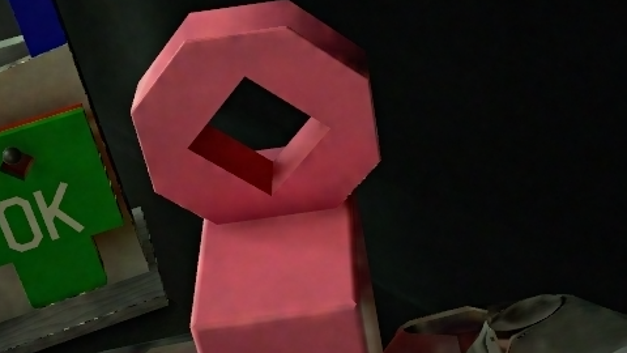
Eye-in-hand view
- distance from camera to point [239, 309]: 4.1 in
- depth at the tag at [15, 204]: 16.6 in
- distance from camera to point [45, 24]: 16.3 in
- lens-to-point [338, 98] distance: 4.2 in
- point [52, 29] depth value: 16.4 in
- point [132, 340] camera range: 18.5 in
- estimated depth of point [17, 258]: 17.0 in
